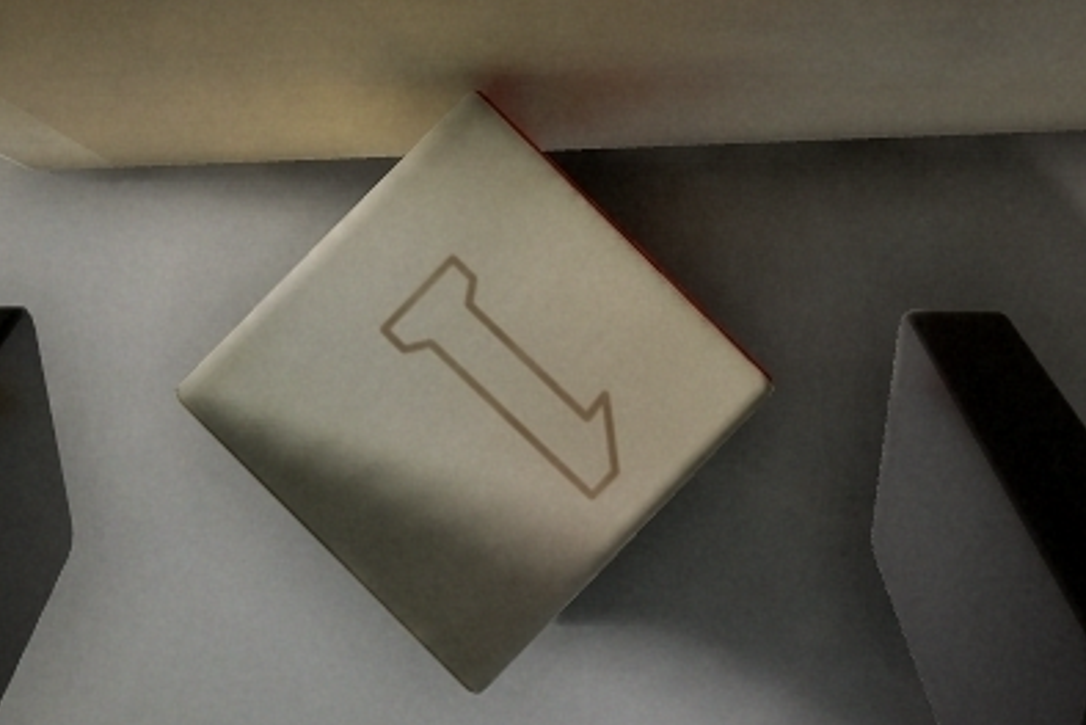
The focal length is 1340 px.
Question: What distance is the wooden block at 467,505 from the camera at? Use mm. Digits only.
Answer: 91

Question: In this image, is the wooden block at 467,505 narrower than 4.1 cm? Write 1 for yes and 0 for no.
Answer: 1

